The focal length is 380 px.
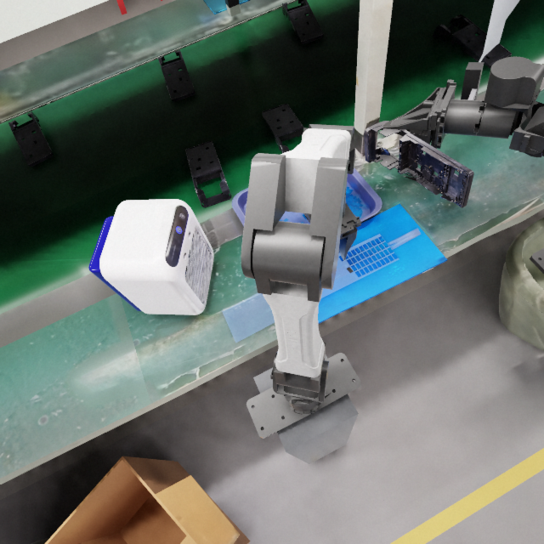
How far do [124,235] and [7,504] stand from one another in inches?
52.63

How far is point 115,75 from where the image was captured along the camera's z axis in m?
1.309

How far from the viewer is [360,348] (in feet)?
4.707

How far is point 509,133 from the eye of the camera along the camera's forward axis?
2.065 feet

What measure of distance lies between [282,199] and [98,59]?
1365 millimetres

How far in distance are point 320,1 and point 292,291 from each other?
137.1cm

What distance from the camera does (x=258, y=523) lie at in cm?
120.9

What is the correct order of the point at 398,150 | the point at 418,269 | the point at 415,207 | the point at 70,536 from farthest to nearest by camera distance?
the point at 70,536
the point at 398,150
the point at 415,207
the point at 418,269

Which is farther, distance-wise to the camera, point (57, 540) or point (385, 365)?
point (385, 365)

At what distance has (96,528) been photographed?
1.090 meters

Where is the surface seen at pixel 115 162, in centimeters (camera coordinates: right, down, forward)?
(-44.6, -31.1, 108.0)

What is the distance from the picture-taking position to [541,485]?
1.147m

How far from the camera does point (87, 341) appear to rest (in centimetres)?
79.3

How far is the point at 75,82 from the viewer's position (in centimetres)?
132.0

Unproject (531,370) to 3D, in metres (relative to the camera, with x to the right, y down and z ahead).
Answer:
(0.894, 0.338, 1.307)

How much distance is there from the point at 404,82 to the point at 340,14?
0.429 m

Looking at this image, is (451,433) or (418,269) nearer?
(418,269)
